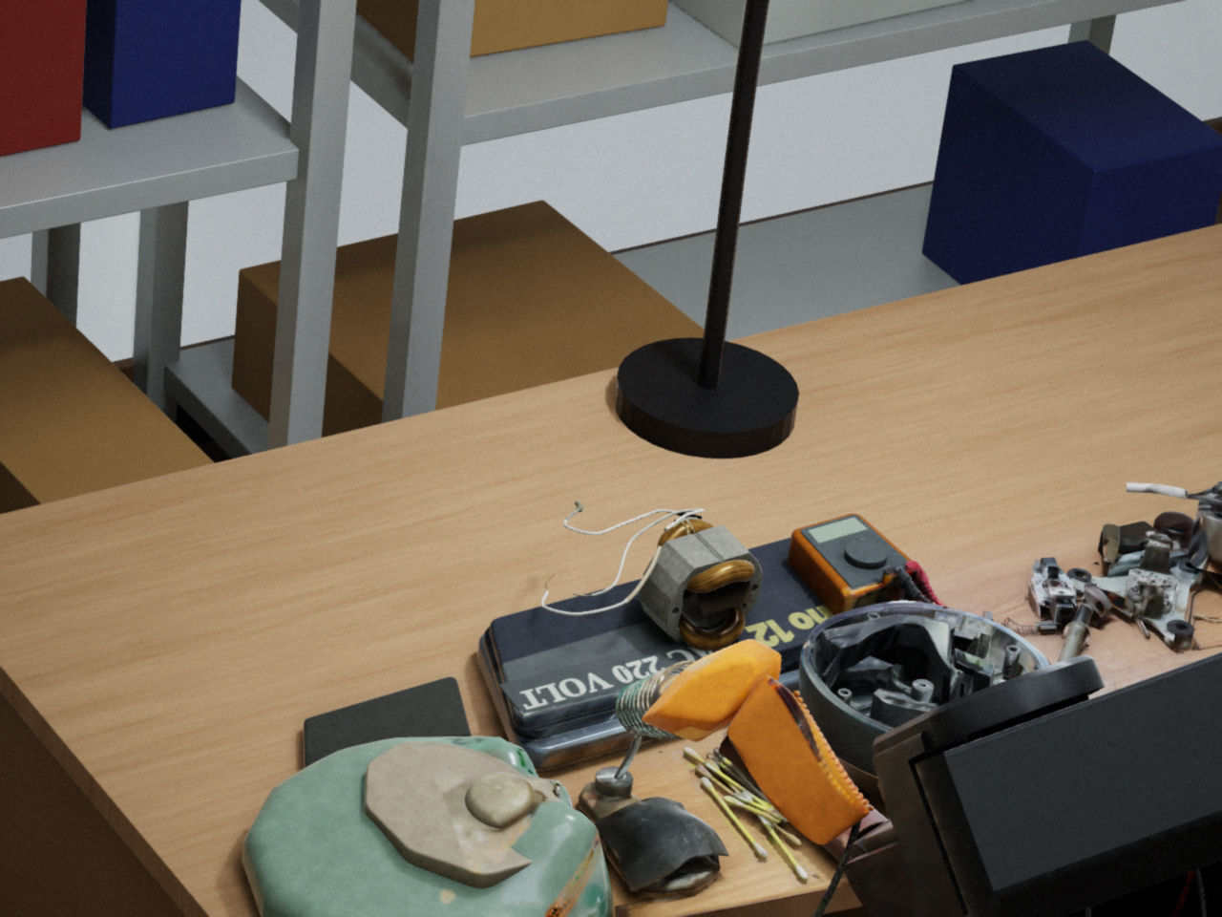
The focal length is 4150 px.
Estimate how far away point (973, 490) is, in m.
2.679
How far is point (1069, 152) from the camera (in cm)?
361.9
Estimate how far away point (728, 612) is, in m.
2.444
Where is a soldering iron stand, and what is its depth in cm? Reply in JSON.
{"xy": [604, 802], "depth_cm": 232.8}
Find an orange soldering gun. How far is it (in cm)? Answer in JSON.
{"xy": [808, 764], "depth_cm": 216.6}
